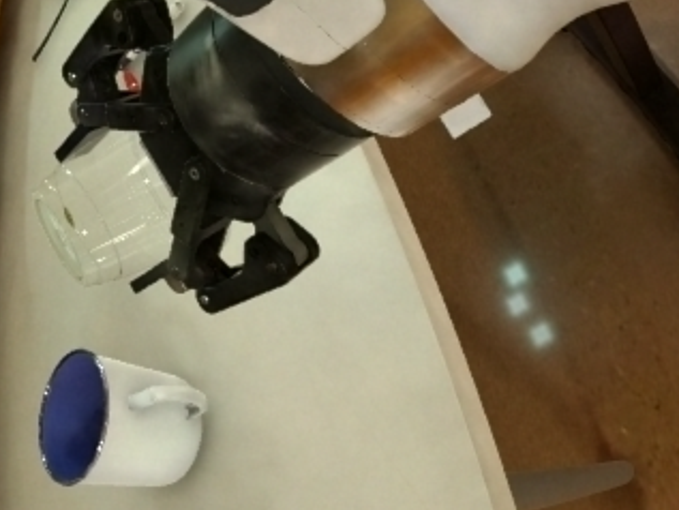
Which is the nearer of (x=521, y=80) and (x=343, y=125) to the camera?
(x=343, y=125)

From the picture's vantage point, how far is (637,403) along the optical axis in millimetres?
935

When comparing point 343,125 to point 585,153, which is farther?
point 585,153

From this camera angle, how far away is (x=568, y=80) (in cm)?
115.7

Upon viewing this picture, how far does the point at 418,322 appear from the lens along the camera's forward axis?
34.7 centimetres

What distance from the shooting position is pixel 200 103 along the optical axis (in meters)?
0.202

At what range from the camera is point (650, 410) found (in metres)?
0.918

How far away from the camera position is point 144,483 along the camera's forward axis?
407 millimetres

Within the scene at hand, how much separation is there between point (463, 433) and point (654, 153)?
0.905m

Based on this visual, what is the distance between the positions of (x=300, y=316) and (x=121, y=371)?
0.416 ft

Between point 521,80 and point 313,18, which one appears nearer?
point 313,18

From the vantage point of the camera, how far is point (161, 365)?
0.481m

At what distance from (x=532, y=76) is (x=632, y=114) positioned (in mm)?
242

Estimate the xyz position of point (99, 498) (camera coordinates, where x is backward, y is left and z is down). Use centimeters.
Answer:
(-48.6, 20.0, 21.7)

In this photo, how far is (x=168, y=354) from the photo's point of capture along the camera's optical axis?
1.575ft

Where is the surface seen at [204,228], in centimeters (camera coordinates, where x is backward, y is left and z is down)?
(-26.9, 5.9, -1.2)

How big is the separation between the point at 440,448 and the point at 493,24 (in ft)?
0.750

